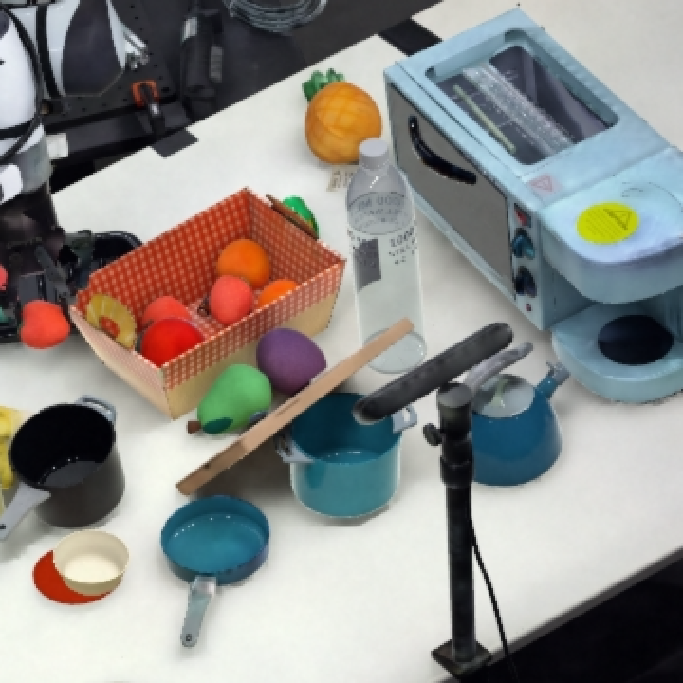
spatial distance the light blue toaster oven at column 587, row 277 to the black pot at column 55, row 477 = 0.61 m
estimated 3D distance, the blue kettle at column 503, row 450 to the orange fruit at column 243, row 253 = 0.43 m
the small red fruit at column 38, row 325 width, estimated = 0.05 m
